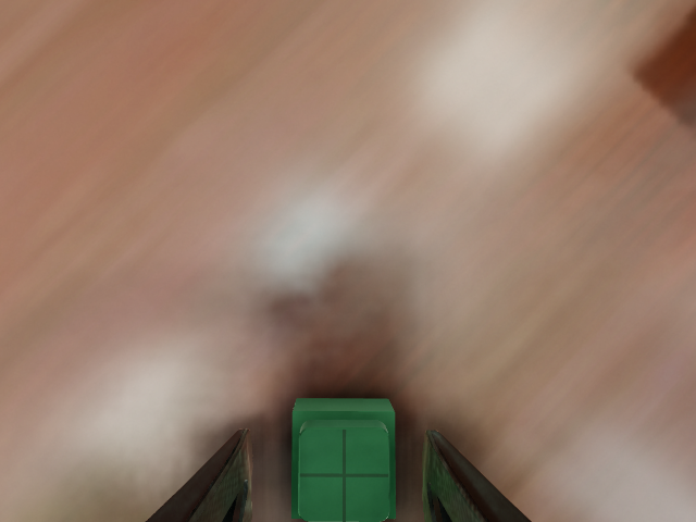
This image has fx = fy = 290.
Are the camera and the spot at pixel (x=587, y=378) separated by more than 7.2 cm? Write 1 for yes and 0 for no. 1
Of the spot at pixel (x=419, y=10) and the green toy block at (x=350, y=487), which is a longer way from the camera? spot at pixel (x=419, y=10)
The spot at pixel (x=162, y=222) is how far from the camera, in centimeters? 9.7
